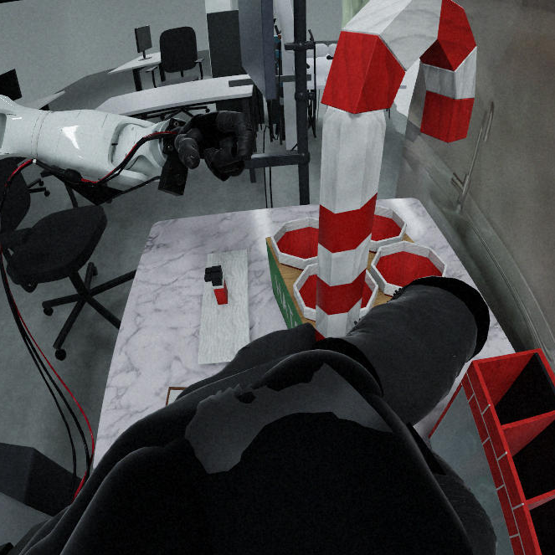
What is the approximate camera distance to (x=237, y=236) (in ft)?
2.70

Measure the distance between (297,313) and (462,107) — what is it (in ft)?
1.32

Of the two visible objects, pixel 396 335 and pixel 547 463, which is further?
pixel 547 463

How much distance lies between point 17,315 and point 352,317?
58.0 cm

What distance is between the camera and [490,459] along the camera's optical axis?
0.23 meters

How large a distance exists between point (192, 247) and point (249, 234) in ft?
0.43

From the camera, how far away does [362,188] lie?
7.9 cm

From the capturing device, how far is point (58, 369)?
147.6 cm

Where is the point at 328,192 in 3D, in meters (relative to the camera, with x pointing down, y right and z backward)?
(-0.020, 0.012, -0.083)

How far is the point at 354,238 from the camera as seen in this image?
0.09m

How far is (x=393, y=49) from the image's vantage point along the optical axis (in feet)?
0.20

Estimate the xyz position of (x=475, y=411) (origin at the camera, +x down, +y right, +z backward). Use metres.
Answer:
(0.120, 0.169, -0.266)

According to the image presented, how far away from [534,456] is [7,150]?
0.81m

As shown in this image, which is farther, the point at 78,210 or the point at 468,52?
the point at 78,210

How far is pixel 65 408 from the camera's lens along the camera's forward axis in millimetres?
1325

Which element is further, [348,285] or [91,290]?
[91,290]

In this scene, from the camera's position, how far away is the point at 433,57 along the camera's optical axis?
0.08 meters
